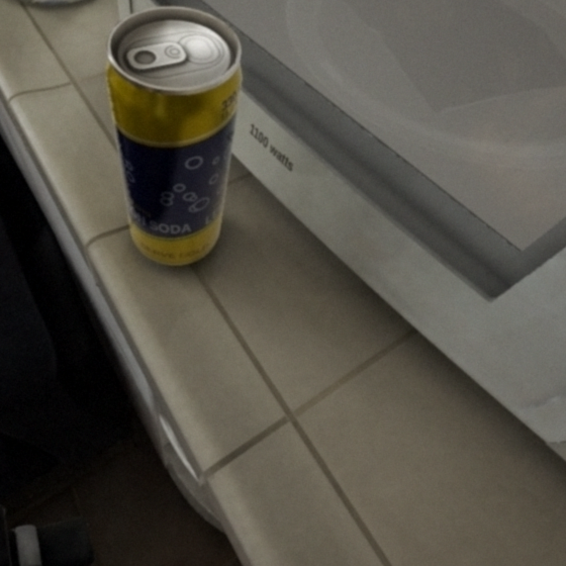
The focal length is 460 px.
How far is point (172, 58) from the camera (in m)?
0.190
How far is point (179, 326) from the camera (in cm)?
27.5
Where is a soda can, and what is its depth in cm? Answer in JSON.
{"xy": [161, 119], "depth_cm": 18.5}
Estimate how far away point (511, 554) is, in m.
0.226
